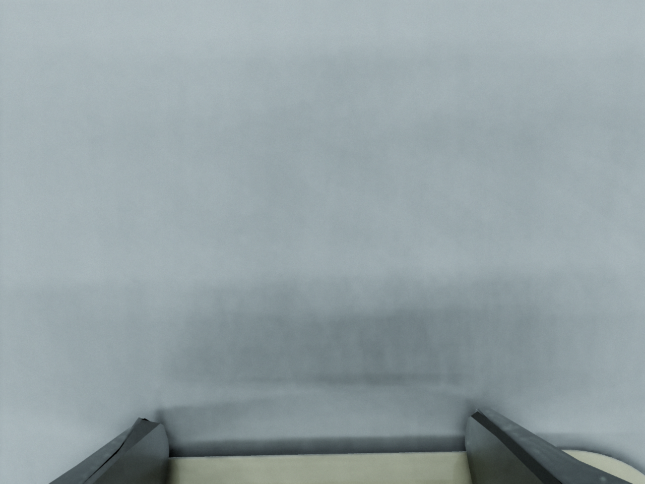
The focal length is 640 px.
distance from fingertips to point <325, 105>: 6.4 centimeters
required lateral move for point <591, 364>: Right
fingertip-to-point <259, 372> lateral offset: 1.1 centimeters to the left
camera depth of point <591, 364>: 14.2 centimeters
